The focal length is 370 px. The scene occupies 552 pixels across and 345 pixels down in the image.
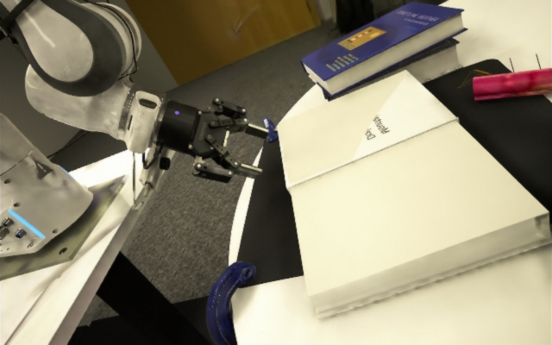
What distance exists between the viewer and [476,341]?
0.303 metres

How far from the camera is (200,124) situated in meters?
0.576

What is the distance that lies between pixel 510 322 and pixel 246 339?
250 millimetres

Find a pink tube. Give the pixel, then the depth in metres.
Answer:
(528, 78), 0.495 metres

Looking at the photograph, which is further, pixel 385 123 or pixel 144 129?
pixel 385 123

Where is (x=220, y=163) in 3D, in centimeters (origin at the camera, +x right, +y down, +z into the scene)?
(-8.8, -1.4, 58.6)

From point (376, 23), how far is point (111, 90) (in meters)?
0.529

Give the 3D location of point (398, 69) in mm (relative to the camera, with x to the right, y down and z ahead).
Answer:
(212, -179, 643)

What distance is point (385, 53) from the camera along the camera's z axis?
633 millimetres

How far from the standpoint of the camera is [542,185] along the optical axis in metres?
0.389

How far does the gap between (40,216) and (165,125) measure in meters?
0.339

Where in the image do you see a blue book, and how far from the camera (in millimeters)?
(373,52), 636 millimeters

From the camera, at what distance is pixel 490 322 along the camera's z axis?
31.0 cm

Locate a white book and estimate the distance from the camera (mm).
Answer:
(412,181), 419 mm

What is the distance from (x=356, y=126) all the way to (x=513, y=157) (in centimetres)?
20.3

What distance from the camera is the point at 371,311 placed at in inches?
14.27

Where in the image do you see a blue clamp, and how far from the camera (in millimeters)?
(222, 328), 429 millimeters

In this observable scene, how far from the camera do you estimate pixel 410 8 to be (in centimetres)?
73.9

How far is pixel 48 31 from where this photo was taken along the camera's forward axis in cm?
38.6

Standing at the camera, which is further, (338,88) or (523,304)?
(338,88)

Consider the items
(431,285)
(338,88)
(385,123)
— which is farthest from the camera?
(338,88)
